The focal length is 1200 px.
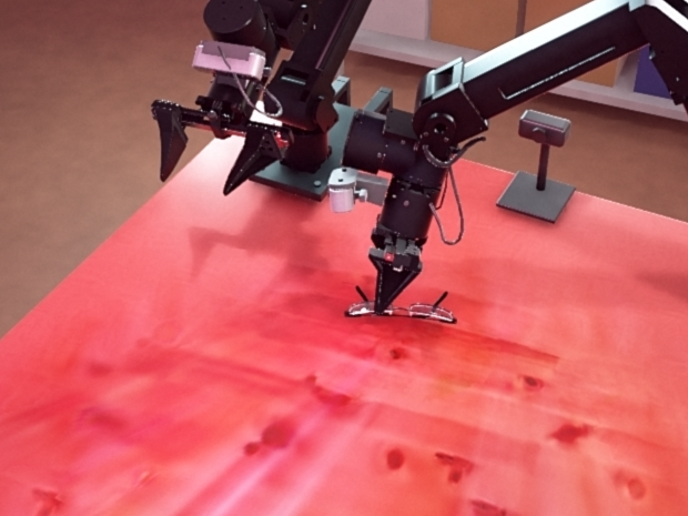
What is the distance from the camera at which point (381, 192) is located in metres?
1.301

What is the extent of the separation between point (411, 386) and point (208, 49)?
1.412 ft

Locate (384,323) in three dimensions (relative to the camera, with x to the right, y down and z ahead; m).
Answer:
(0.047, 0.076, 1.394)

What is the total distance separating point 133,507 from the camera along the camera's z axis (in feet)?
3.936

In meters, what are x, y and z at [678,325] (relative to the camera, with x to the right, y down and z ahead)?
(0.383, 0.077, 1.387)

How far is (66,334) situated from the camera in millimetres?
1386

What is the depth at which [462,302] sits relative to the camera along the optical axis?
1.420m

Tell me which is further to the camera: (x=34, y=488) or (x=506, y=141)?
(x=506, y=141)

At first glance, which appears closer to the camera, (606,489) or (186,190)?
(606,489)

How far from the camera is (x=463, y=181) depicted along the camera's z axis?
5.234 feet

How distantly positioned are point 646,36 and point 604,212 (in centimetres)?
44.1

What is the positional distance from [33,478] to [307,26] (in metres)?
0.602

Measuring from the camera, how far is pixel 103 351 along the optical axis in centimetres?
136.5

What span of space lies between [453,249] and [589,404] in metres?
0.287

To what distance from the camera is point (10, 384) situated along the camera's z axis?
132.7cm

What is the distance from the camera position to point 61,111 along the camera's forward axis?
3.055 meters

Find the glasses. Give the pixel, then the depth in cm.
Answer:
[363, 305], 136.8 cm

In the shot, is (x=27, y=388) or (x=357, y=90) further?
(x=357, y=90)
